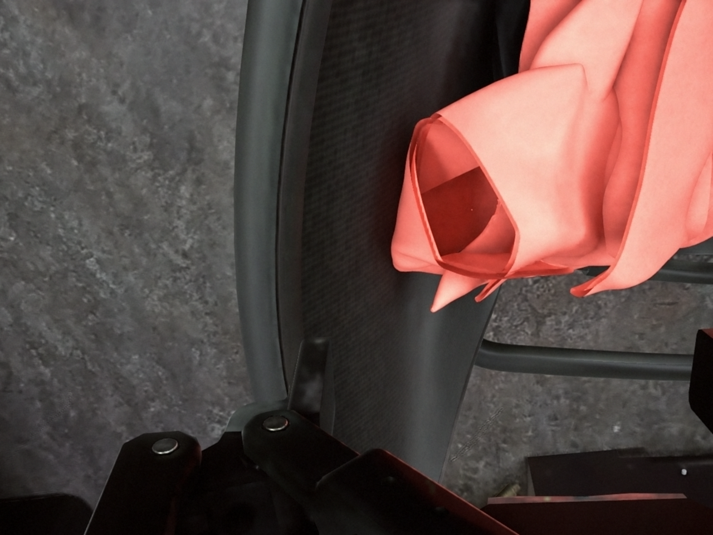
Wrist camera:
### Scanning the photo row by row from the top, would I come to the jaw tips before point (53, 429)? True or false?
True.

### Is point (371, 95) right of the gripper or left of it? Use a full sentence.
From the hand's current position, point (371, 95) is to the left.

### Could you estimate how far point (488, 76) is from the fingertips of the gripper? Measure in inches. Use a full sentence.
Point (488, 76) lies roughly 12in from the fingertips.

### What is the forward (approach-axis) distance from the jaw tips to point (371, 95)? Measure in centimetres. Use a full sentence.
Along where the gripper points, the separation between its tips and point (371, 95) is 9cm.

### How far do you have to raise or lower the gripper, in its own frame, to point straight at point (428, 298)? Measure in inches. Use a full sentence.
In the gripper's own frame, the vertical correction needed to align with point (428, 298) is 3in down.

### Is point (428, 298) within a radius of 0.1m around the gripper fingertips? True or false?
False

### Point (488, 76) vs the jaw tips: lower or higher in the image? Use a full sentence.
Point (488, 76) is higher in the image.

